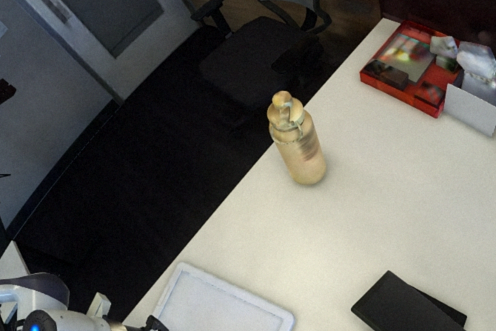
[INFO] camera-nearest of the white lid at column 230, row 329 and the chair at column 250, row 78: white lid
[INFO] range the white lid at column 230, row 329 to the tan water bottle at column 303, row 161 (metres): 0.40
[INFO] the tan water bottle at column 303, row 161 width (real) (metres): 0.09
[INFO] depth of the tan water bottle at column 303, row 161 (metres): 0.70
